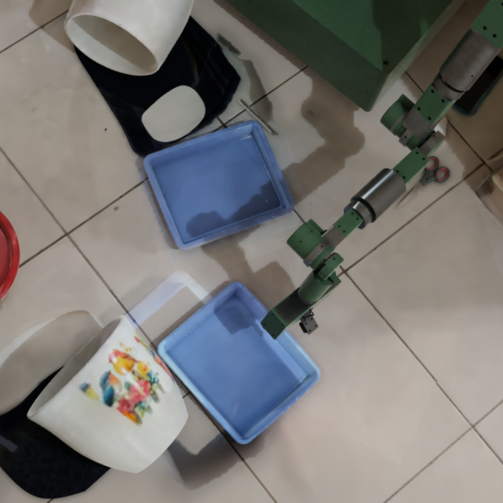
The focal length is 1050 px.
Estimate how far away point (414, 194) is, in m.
2.258
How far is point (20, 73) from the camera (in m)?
2.211
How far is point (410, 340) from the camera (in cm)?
217.4
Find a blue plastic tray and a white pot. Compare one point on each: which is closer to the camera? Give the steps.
Blue plastic tray: pixel (228, 354), depth ≈ 211.1 cm
White pot: pixel (133, 421), depth ≈ 184.6 cm
Depths: 184.6 < 211.1
Answer: white pot
